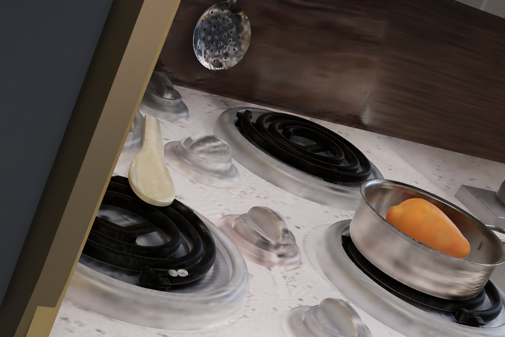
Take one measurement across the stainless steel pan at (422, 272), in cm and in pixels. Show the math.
Physical span ≈ 8.7 cm
Opposite edges: (354, 211), (493, 271)
Apparent span = √((493 − 354)² + (271 − 211)²) = 151 px
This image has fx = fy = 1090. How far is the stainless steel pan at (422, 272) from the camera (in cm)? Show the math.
Depth = focal length × physical span / apparent span = 1090 × 8.7 / 151 = 62.8 cm
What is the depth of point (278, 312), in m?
0.570
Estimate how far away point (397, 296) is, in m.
0.630
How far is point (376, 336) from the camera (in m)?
0.592
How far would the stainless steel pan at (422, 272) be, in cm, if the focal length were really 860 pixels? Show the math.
Depth = focal length × physical span / apparent span = 860 × 8.7 / 151 = 49.5 cm
